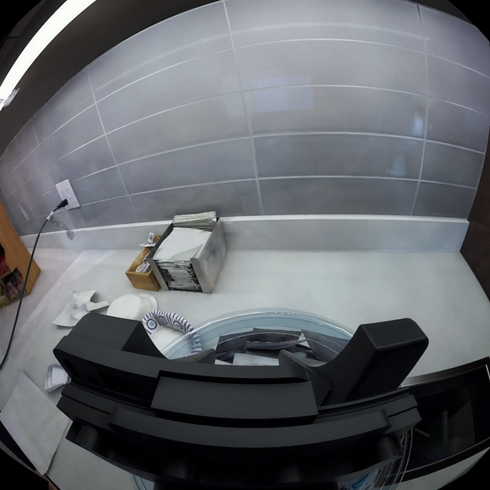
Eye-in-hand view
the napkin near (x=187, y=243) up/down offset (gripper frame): 5.8 cm down
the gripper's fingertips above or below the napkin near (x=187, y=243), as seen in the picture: below
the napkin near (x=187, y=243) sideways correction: 14.4 cm to the left
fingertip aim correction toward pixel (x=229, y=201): 5.0 cm to the left, 2.3 cm up
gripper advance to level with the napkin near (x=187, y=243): 35.7 cm
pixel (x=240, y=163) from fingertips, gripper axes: 2.0 cm to the left, 11.8 cm up, 40.9 cm forward
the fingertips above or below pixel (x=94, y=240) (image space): below
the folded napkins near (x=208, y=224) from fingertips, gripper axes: 10.3 cm to the left, 3.2 cm down, 42.2 cm forward
